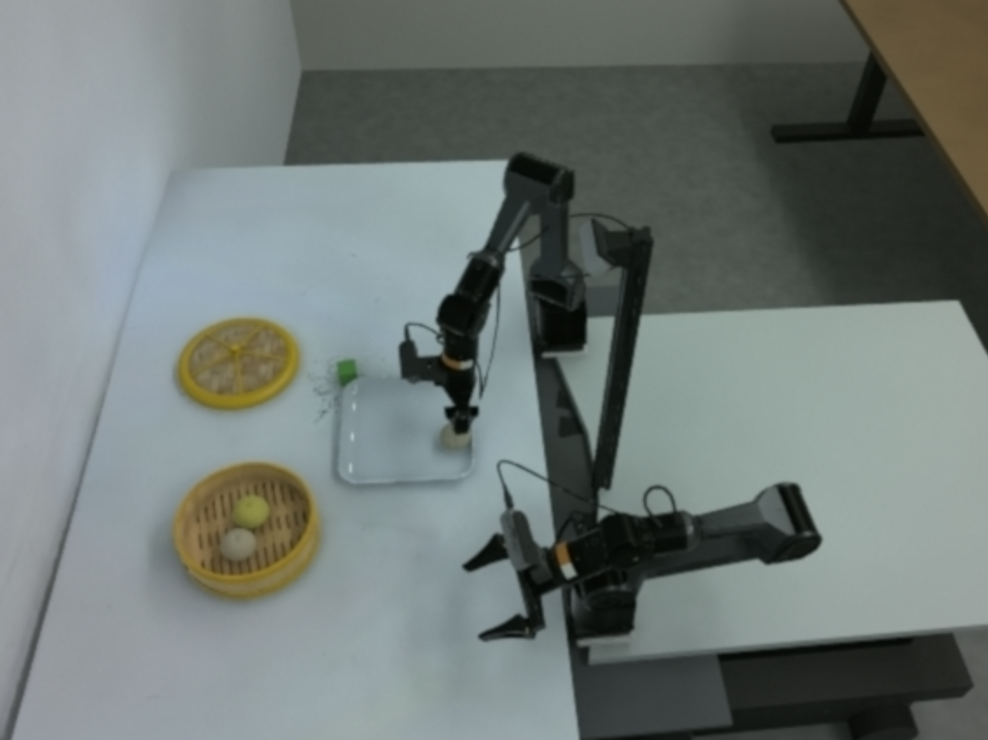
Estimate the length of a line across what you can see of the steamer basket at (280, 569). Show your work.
Physical size: about 21.4 cm
Edges: (183, 561), (312, 497)
Size in pixels = sqrt((312 - 183)^2 + (561 - 497)^2) = 144 px
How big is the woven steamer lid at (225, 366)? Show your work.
Physical size: about 21.4 cm
Edges: (178, 378), (298, 348)
Size in pixels = sqrt((298 - 178)^2 + (378 - 348)^2) = 124 px
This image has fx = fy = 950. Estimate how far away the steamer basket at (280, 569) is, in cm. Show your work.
Distance from the camera = focal length * physical size / size in pixels = 950 * 21.4 / 144 = 141.2 cm
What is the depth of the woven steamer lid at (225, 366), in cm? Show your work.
Distance from the camera = focal length * physical size / size in pixels = 950 * 21.4 / 124 = 164.0 cm
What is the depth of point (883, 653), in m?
1.98
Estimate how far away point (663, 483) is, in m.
1.66
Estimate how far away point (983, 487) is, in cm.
169.3
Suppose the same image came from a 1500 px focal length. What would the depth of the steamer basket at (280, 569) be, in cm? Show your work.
Distance from the camera = focal length * physical size / size in pixels = 1500 * 21.4 / 144 = 222.9 cm
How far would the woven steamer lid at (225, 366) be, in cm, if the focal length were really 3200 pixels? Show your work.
Distance from the camera = focal length * physical size / size in pixels = 3200 * 21.4 / 124 = 552.3 cm
